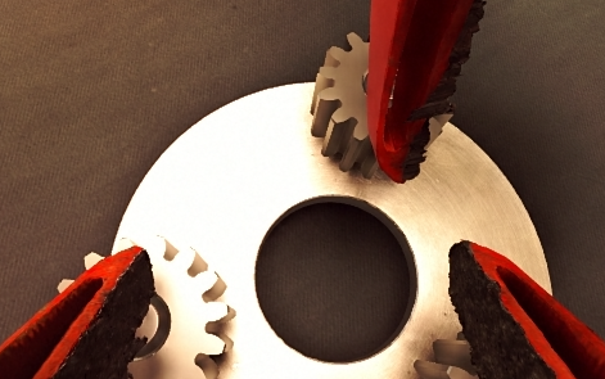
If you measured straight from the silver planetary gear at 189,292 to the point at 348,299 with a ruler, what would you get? Around 5.6 centimeters.
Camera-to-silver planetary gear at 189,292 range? Around 10.1 centimeters.
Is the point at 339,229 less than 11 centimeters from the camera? No.
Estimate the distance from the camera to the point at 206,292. Around 10.4 centimeters.
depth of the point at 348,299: Around 13.6 centimeters.
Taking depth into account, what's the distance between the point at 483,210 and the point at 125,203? Around 12.0 centimeters.
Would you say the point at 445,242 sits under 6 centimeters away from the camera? No.
